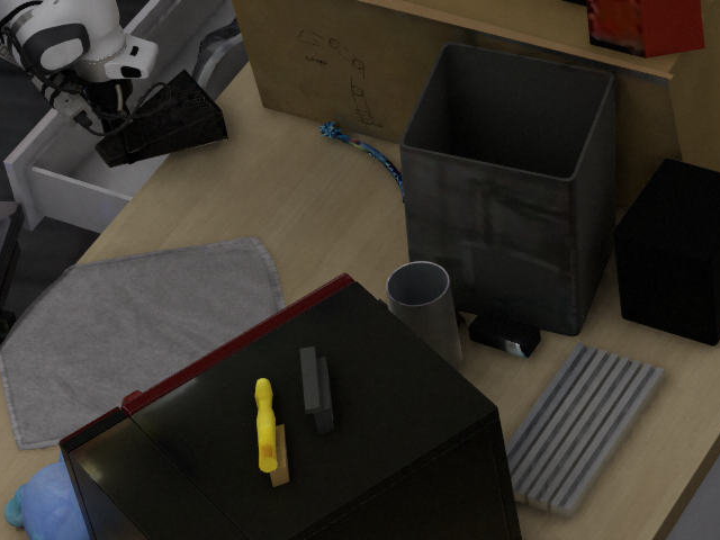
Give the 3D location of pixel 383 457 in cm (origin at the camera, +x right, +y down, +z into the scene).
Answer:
(3.0, 24.1, 384.2)

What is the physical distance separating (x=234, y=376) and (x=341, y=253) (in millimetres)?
610

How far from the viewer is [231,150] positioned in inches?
187.55

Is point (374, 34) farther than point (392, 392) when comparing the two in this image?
Yes

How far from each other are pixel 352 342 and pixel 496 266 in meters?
0.40

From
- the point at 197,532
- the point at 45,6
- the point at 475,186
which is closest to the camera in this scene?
the point at 197,532

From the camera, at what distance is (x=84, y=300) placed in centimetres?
455.4

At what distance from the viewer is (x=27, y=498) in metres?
4.14

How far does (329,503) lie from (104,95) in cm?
107.2

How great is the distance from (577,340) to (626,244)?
7.28 inches

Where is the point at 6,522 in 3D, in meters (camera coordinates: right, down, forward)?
(-0.504, 0.360, 4.251)

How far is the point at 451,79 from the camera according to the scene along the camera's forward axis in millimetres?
4422

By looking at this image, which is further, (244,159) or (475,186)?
(244,159)

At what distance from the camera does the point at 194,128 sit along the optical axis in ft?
15.53

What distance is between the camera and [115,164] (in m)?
4.73

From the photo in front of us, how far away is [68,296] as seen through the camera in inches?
179.77

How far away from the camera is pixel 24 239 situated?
19.854ft
